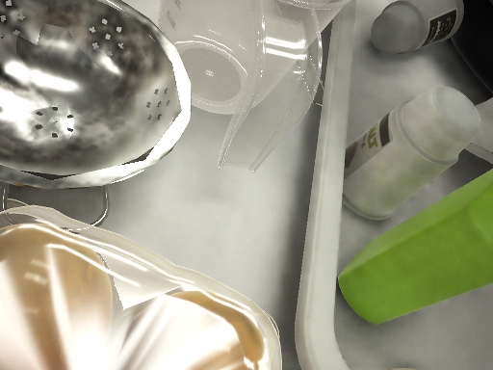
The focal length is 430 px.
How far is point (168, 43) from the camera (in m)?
0.184
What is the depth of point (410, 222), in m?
0.184
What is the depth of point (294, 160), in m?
0.236
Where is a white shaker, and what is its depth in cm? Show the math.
Position in the image: (407, 140)
Edge pixels: (380, 119), (430, 181)
Apparent size = sqrt((430 - 380)^2 + (181 - 119)^2) = 80 px
Actual size ≈ 3.7 cm
Distance from the camera = focal length * actual size / apparent size = 430 * 3.7 / 80 = 19.9 cm
